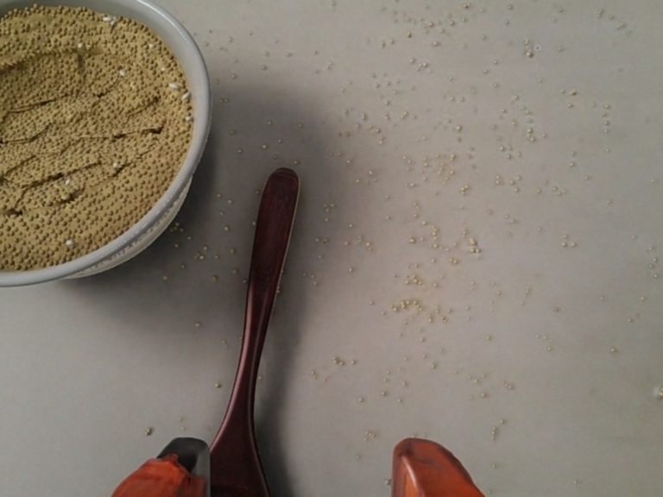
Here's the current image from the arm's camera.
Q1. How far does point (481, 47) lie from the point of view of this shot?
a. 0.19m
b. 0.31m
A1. b

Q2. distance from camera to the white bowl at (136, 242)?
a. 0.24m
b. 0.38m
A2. a

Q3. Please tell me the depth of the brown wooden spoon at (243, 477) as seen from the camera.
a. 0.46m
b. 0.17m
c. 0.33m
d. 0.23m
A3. d

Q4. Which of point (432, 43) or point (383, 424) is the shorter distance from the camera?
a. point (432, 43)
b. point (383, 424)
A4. b

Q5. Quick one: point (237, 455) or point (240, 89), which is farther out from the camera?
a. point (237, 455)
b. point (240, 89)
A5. b

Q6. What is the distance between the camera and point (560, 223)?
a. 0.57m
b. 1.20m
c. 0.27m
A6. c

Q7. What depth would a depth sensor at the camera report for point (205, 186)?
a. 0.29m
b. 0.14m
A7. a

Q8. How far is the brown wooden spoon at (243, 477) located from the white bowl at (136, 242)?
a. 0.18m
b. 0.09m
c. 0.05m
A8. b

